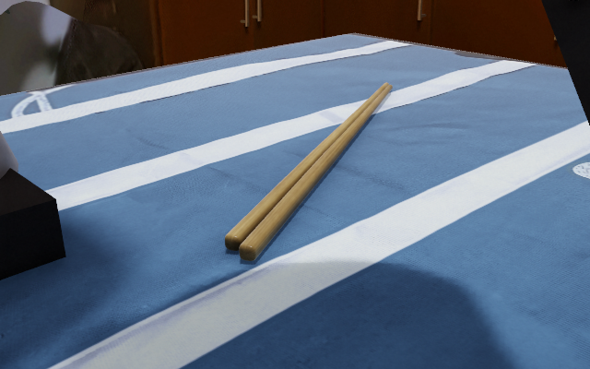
Operator: 600 millimetres: is the tan wooden chopstick at pixel <251, 244> farther than that from the camera? Return a boolean.
Robot: false
Operator: I want to know how far the spot at pixel <8, 192> is from the camera. In millimeters, please.
Robot: 263 millimetres
Operator: Is the spot at pixel <299, 171> more in the foreground than the spot at pixel <25, 191>? Return a boolean.
Robot: false
Operator: please estimate depth for the spot at pixel <25, 183>
In millimeters, please.
Robot: 272 millimetres
Operator: Distance from camera: which is greater, the spot at pixel <320, 154> or the spot at pixel <551, 22>?
Robot: the spot at pixel <320, 154>
Operator: How far away from the viewer does the spot at pixel <288, 185> sit? In millimeters, please.
Robot: 316 millimetres
Operator: Work out how far the tan wooden chopstick at pixel <251, 244> is from the spot at pixel <25, 191>. In millimeters, please.
Robot: 92 millimetres
